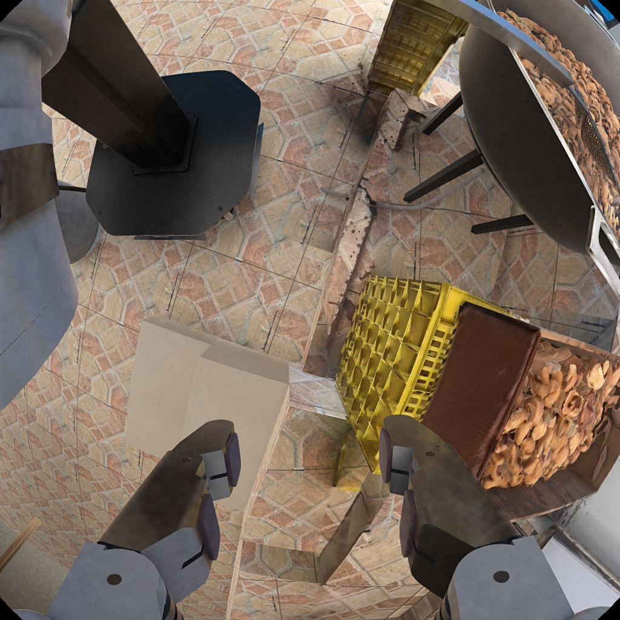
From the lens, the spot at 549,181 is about 26.2 cm away.
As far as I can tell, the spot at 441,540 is 6.9 cm from the camera.
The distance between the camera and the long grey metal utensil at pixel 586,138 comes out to 25.5 cm.
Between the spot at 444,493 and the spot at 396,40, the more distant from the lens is the spot at 396,40.
